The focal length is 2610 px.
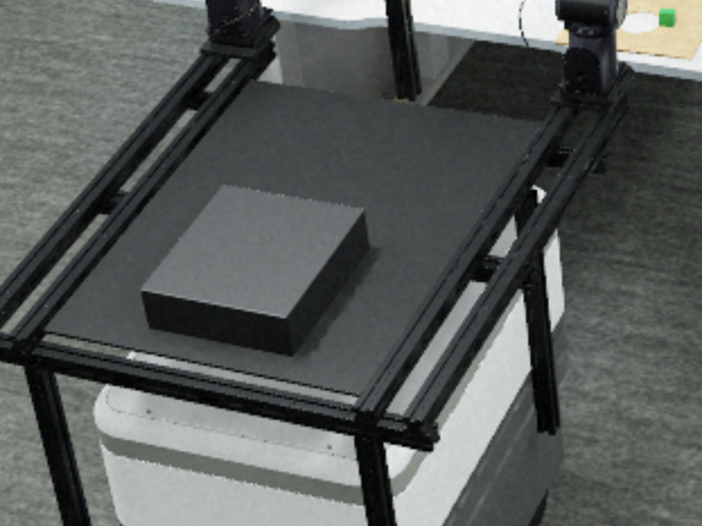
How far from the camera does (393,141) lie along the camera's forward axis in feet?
12.968

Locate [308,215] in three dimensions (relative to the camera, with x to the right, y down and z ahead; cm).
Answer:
(-6.1, -6.7, 370.3)

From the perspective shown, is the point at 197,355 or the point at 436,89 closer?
the point at 197,355

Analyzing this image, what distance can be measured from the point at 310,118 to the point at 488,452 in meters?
0.583

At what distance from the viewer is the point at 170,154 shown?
3.988 meters

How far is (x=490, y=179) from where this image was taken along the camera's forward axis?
384.1 centimetres

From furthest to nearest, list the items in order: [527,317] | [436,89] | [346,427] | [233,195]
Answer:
1. [436,89]
2. [527,317]
3. [233,195]
4. [346,427]

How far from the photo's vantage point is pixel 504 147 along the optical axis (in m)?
3.902

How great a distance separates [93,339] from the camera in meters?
3.647

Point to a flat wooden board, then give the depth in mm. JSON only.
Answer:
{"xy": [682, 39], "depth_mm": 4080}

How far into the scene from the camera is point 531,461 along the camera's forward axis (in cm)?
422.6

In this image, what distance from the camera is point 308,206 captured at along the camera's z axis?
3721 mm

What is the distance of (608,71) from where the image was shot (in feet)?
12.816

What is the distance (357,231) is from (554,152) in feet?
1.271

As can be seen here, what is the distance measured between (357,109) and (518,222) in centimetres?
32.2

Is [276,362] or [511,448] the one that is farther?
[511,448]

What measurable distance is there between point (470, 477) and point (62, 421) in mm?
623

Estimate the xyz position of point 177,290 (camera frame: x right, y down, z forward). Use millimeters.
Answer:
(-240, 37, 3599)
